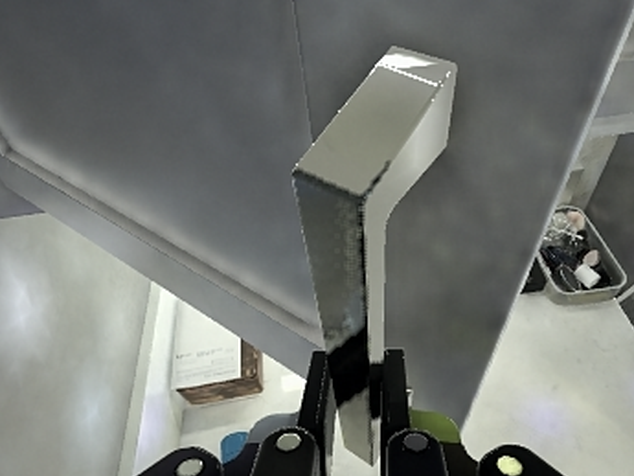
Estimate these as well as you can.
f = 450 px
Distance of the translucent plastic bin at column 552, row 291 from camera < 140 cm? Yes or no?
Yes
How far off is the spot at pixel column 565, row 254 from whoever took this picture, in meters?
0.855 m from the camera.
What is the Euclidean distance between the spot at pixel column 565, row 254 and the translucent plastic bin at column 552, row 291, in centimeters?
Estimated: 9.5 cm.
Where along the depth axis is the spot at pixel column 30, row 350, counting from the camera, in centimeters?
The depth is 47.3 cm.
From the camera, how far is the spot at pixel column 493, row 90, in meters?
Close to 0.070 m.
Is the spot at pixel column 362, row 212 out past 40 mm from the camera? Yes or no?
Yes
